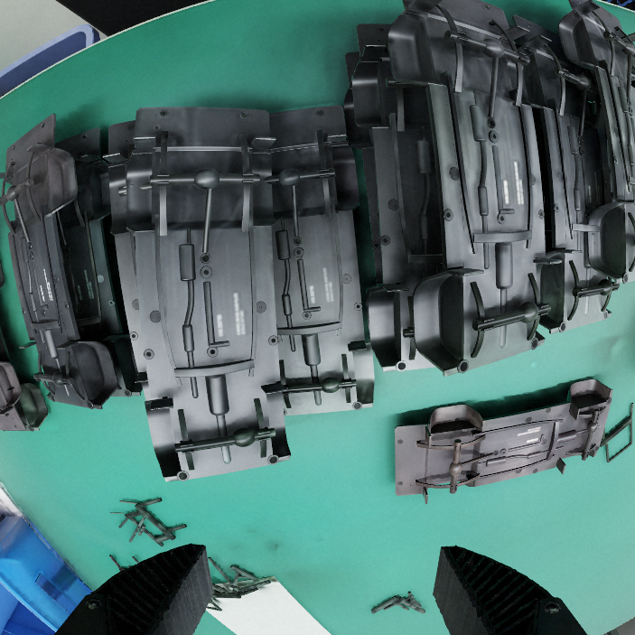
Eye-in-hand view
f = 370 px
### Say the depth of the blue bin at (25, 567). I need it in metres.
0.294 meters

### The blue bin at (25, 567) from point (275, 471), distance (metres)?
0.404 meters

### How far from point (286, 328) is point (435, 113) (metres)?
0.147 meters

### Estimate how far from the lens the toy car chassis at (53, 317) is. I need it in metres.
0.198 meters

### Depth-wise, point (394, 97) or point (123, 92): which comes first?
point (394, 97)

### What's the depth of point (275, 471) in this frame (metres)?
0.288 meters

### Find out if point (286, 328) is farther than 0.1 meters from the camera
yes

